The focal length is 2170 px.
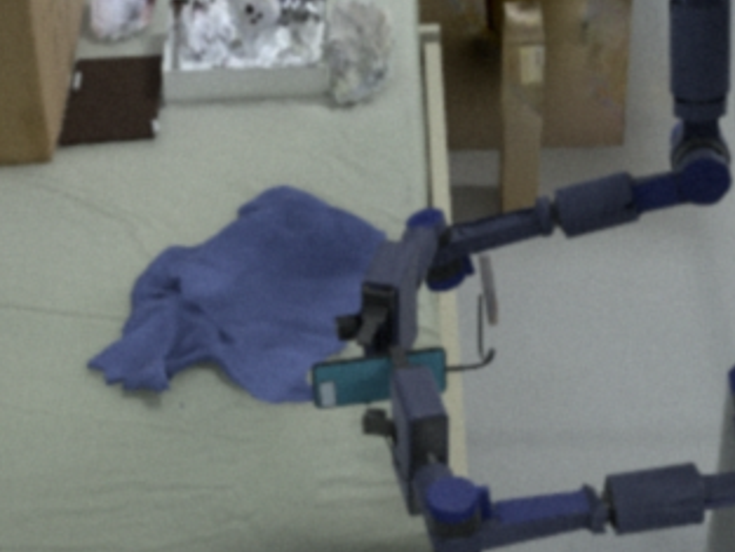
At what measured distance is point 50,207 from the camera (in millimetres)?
3452

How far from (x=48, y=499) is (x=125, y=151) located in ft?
2.707

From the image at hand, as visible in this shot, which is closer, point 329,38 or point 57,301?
point 57,301

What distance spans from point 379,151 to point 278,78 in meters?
0.233

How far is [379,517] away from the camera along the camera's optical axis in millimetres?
2888

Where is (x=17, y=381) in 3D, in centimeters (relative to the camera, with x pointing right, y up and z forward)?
(-50.7, -15.3, 312.1)

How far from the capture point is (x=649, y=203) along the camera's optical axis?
2711 millimetres

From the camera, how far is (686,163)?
2692 mm

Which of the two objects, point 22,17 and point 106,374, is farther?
point 22,17

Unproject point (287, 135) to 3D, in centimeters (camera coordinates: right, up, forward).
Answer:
(-13.2, 23.3, 359.8)

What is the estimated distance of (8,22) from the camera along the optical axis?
11.165ft

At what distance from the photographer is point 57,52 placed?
11.855ft

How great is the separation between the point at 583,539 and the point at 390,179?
71.3 centimetres

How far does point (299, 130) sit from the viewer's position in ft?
11.838

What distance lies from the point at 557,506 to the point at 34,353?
44.66 inches

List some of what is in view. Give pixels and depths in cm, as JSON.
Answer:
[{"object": "narrow cardboard box", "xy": [522, 97], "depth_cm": 399.4}, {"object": "dark brown flat panel", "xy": [120, 102], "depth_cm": 367.3}, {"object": "crumpled plastic bag", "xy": [362, 69], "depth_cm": 364.4}, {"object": "smartphone", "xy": [369, 374], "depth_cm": 251.6}, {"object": "blue shirt", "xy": [297, 254], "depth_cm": 330.0}]

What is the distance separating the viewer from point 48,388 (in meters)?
3.108
